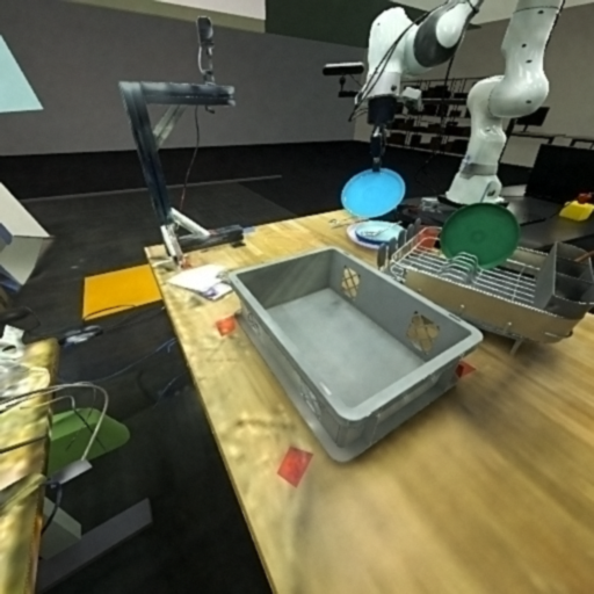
Prompt: Compute the depth of the green plate at 468,232 in camera coordinates. (in inches) Round it.
Response: 30 inches

Prompt: i need the depth for the spot at 498,154
(in inches) Round it.
Response: 38 inches

Prompt: Checking: how far is the spot at 461,317 from my camera right now? (in inches) Round it.
Response: 24 inches

Prompt: I'm trying to figure out if the blue plate at 378,189 or the grey plastic bin at 359,363 is closer to the camera. Which?
Response: the grey plastic bin

